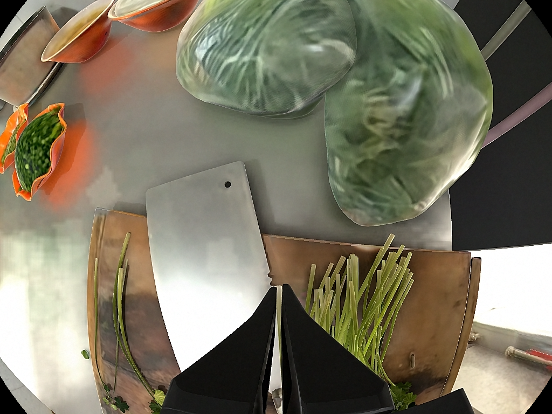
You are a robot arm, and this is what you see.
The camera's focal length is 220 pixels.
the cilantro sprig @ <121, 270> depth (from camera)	15.9 cm
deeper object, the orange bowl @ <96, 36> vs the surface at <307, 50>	The orange bowl @ <96, 36>
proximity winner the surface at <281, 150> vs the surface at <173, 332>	The surface at <173, 332>
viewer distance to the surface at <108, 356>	14.9 cm
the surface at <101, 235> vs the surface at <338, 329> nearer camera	The surface at <338, 329>
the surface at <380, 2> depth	9.9 cm
